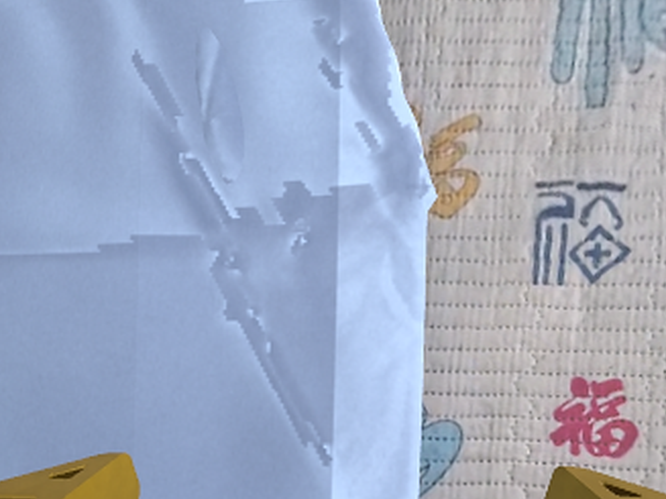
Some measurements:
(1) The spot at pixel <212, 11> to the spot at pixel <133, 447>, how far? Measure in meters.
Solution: Around 0.221 m.
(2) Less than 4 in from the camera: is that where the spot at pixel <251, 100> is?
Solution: no
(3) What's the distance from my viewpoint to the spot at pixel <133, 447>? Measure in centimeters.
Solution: Close to 17.7 cm.
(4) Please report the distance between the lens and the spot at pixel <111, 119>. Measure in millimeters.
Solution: 222 mm.
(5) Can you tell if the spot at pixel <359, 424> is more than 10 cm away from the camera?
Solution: yes
